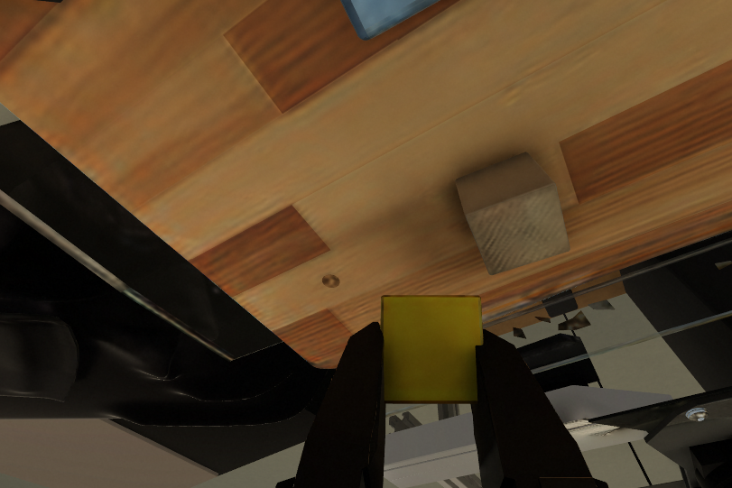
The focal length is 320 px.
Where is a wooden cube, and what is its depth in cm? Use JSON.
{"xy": [510, 233], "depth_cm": 10.8}
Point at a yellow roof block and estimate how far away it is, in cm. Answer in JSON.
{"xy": [412, 369], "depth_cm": 8.7}
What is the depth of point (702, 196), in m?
0.132
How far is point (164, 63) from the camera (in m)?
0.107
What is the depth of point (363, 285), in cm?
16.0
